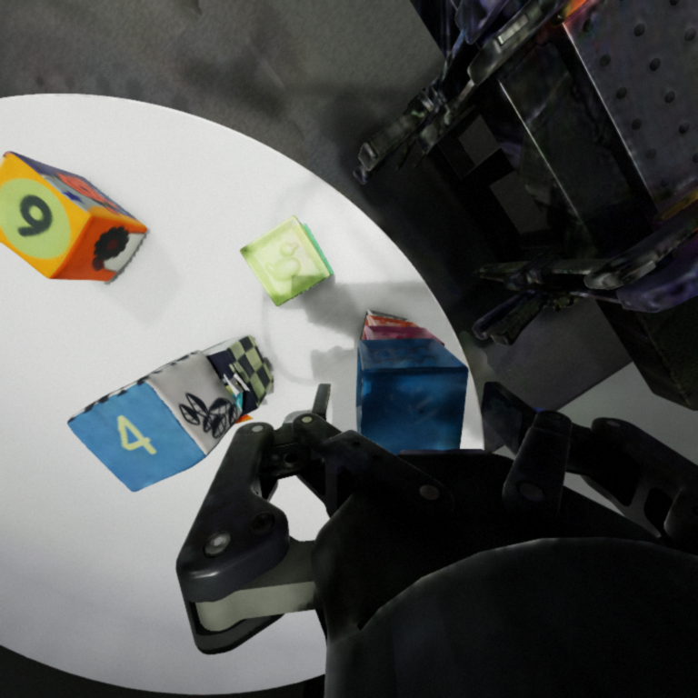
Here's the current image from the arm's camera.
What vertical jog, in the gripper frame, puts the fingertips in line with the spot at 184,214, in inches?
5.0 in up

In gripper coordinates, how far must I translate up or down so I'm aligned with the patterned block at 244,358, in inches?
1.1 in down

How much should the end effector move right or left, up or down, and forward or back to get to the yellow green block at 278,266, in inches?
3.6 in left, then 2.8 in up, then 3.3 in forward

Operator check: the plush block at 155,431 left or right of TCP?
Left

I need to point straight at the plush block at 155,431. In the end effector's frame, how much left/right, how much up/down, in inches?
7.1 in left, then 1.9 in down

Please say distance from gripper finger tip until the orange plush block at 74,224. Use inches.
Roughly 12.4 in

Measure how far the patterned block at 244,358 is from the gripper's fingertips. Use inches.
Roughly 8.1 in

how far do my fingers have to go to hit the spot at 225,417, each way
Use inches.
5.9 in left, then 2.6 in down, then 3.0 in forward

